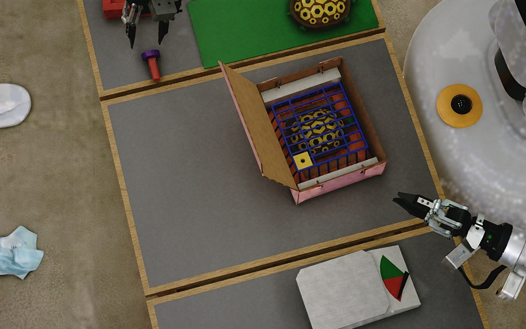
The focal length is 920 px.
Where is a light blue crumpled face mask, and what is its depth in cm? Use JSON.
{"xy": [16, 254], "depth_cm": 202.2}
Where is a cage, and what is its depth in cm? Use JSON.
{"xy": [299, 165], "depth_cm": 178.1}
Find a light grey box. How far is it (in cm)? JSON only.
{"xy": [326, 293], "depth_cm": 168.6}
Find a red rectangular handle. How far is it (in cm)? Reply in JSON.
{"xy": [153, 67], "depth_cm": 189.5}
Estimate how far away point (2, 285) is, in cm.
201.4
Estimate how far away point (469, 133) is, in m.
1.86
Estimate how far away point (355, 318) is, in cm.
167.1
